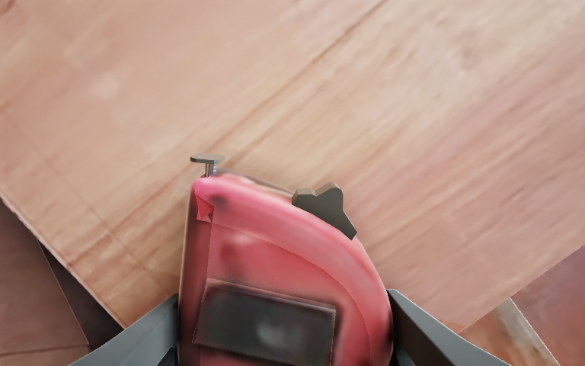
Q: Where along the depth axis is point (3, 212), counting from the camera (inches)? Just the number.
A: 7.6
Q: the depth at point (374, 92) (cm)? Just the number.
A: 12.6
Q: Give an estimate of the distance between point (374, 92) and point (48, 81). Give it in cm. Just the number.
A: 10.6
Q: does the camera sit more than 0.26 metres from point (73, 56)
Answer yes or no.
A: No
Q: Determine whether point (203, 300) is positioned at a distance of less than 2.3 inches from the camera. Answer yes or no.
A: No
